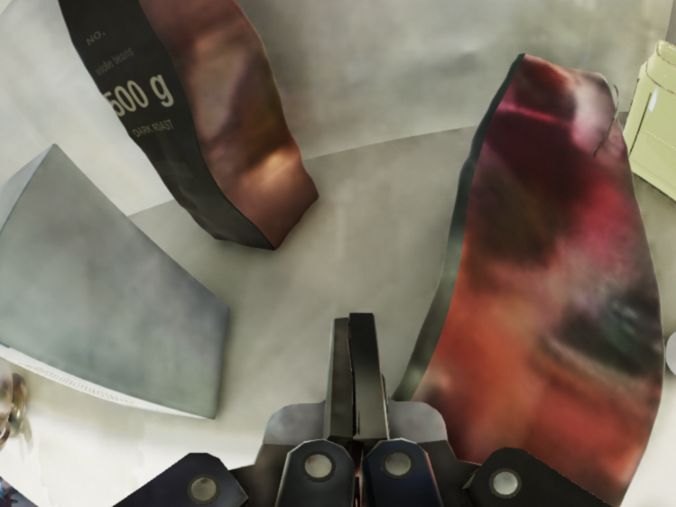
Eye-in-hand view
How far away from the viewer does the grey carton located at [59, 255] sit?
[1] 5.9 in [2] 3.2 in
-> [2] 3.2 in
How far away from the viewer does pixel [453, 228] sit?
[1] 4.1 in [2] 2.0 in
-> [1] 4.1 in
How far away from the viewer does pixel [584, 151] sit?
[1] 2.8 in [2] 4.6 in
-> [2] 4.6 in
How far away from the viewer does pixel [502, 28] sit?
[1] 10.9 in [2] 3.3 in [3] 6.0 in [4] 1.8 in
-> [3] 6.0 in
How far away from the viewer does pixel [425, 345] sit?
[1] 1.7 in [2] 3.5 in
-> [2] 3.5 in
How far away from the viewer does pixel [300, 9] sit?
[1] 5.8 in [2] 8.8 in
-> [1] 5.8 in
